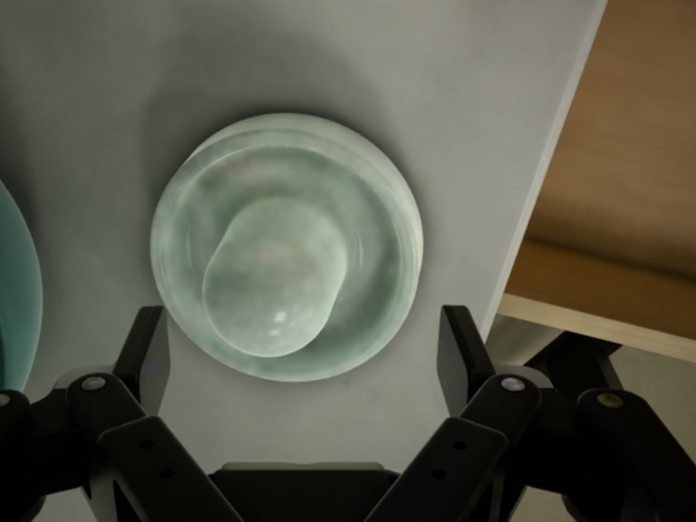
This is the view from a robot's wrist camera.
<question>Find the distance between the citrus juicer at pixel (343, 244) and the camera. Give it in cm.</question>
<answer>Maybe 25.3 cm.</answer>
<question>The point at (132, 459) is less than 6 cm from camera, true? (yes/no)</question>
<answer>no</answer>
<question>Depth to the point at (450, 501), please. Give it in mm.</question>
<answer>It's about 113 mm away.</answer>
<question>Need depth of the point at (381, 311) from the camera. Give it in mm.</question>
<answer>Roughly 267 mm from the viewpoint.</answer>
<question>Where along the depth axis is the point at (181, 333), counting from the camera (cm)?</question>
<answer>About 29.5 cm from the camera.</answer>
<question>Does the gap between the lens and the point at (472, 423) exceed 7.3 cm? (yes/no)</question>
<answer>yes</answer>
